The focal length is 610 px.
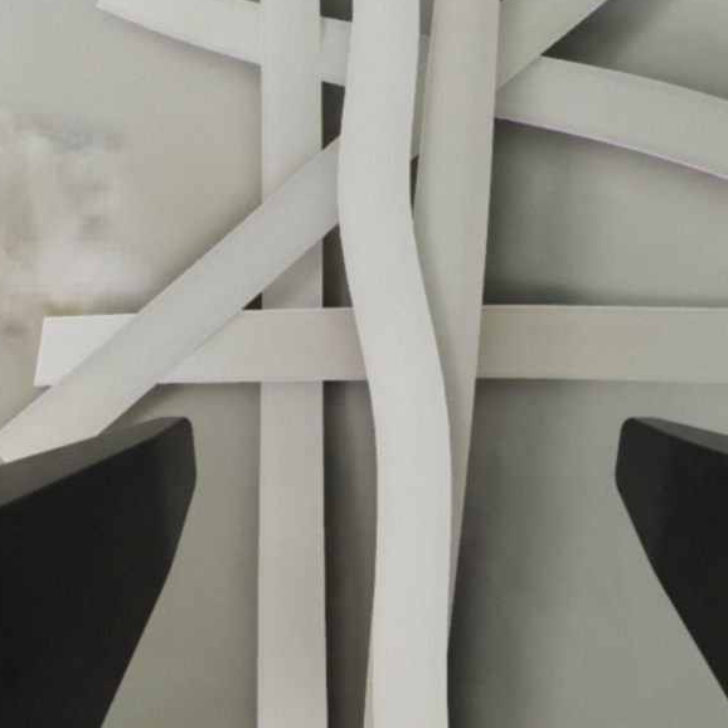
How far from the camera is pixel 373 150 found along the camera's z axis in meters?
0.162

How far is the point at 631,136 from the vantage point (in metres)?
0.166

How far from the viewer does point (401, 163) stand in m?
0.161

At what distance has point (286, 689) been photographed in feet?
0.500

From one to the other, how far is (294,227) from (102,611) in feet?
0.413

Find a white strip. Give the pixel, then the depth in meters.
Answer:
[396, 287], 0.156 meters

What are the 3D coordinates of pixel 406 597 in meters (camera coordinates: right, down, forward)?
(0.010, 0.056, 0.146)

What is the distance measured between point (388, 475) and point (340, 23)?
0.132 meters

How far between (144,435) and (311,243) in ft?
0.344

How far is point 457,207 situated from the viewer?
0.527 feet

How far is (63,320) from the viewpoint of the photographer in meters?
0.178

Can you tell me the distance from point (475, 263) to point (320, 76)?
0.074m

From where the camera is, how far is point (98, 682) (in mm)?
61

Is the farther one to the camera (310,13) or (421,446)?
(310,13)

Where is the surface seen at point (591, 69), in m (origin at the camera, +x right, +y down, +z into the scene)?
(0.062, -0.081, 0.170)

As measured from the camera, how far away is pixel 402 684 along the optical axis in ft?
0.473
